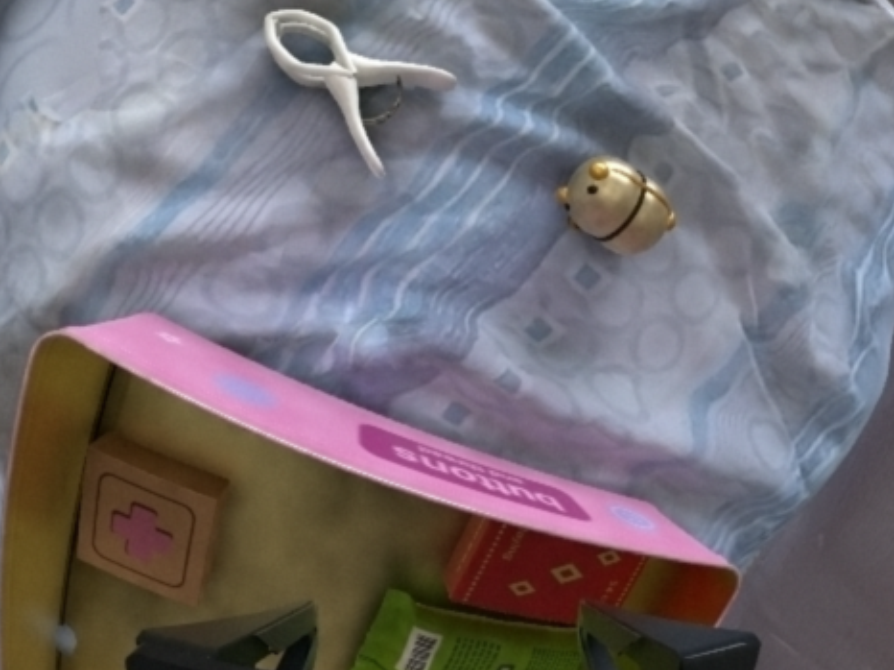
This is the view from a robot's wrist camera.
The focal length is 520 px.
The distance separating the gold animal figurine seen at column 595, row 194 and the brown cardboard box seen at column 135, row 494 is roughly 218mm.
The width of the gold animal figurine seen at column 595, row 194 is 44mm.
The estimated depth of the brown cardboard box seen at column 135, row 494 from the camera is 166mm.
